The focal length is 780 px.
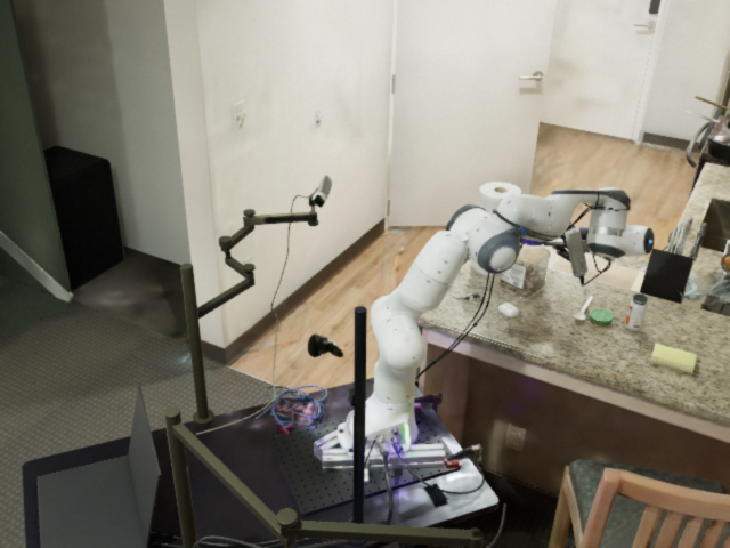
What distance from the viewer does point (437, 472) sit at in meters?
2.097

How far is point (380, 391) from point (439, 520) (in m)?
0.357

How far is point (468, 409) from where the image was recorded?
3044 mm

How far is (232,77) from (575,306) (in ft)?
5.468

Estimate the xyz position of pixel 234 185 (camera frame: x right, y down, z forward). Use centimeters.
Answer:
(-56.7, -38.4, 336.9)

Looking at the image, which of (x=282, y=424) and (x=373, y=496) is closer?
(x=373, y=496)

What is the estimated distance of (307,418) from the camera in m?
2.291

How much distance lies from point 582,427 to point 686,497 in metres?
1.162

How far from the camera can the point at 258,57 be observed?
3273 millimetres

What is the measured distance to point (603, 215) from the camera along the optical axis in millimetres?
2049

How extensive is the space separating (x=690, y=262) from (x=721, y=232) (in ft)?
3.663

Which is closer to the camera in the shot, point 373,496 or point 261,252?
point 373,496

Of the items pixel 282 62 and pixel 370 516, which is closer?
pixel 370 516

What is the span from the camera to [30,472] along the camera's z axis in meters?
2.086

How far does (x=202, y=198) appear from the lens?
327.7 cm

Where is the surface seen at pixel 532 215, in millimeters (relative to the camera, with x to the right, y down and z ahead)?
(405, -142, 1879)

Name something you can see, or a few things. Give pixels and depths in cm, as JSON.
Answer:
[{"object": "laptop", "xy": [115, 510], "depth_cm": 195.3}, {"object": "yellow block", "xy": [663, 351], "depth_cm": 219.4}]

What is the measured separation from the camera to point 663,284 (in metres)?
2.520
